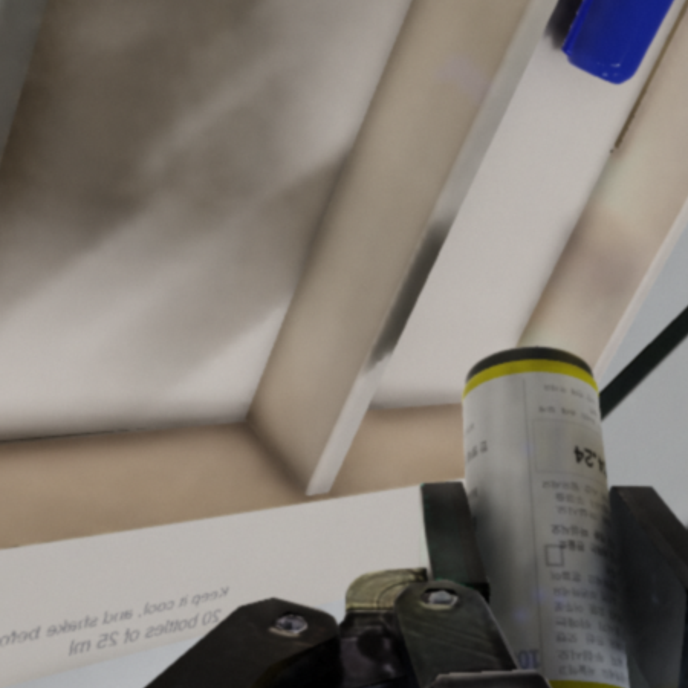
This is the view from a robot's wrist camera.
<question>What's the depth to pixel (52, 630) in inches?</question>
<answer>7.0</answer>
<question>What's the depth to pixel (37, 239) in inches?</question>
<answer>6.4</answer>
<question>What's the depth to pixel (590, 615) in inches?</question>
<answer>5.8</answer>
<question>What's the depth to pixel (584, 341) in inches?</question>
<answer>10.3</answer>
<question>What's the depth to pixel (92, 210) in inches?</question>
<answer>6.6</answer>
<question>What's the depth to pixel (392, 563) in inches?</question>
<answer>9.6</answer>
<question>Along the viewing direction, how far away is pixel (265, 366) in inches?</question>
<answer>8.5</answer>
